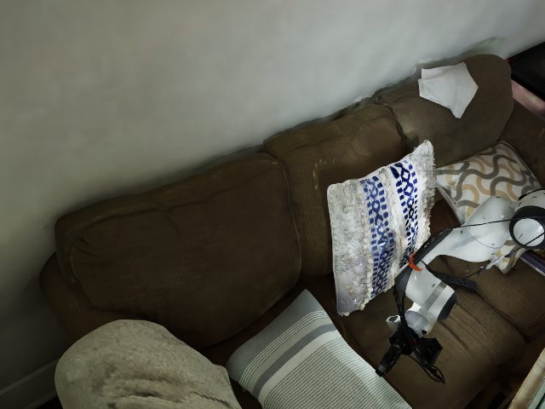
From where the camera sits, does the surface at (96, 370) lie nearer than the white cloth @ (433, 86)? Reply YES or NO. YES
Which is further into the scene, the white fringed pillow @ (389, 203) or the surface at (84, 262)? the white fringed pillow @ (389, 203)
Report the depth difference of the surface at (368, 245) with respect to the surface at (141, 282). Measure in metres. 0.30 metres
How far is the brown couch cushion @ (222, 234) from where the picture was taken? Measure in metres. 1.69 metres
